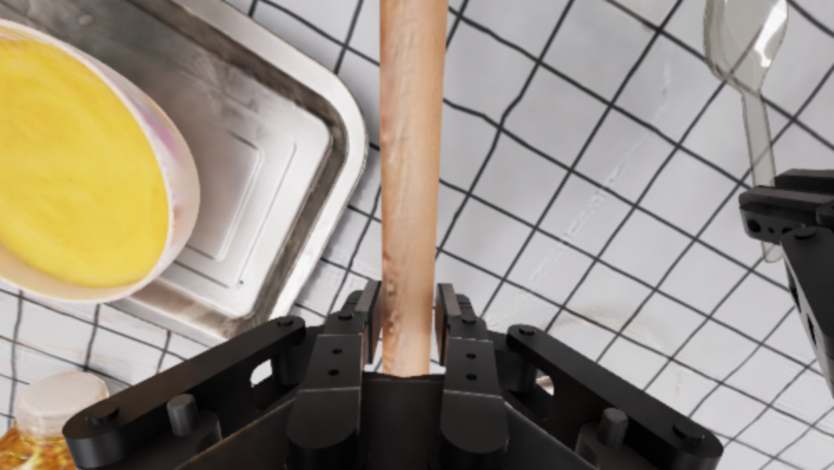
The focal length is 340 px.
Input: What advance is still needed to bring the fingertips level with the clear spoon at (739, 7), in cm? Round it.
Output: 2 centimetres from the fingertips.
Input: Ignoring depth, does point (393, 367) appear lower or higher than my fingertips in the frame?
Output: In the frame, point (393, 367) appears lower than the fingertips.
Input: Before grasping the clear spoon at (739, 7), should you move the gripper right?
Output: Yes
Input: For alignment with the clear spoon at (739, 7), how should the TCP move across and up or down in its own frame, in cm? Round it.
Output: It's 13 centimetres to the right and 12 centimetres up.
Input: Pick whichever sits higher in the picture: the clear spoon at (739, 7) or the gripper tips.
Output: The clear spoon at (739, 7) is higher in the picture.
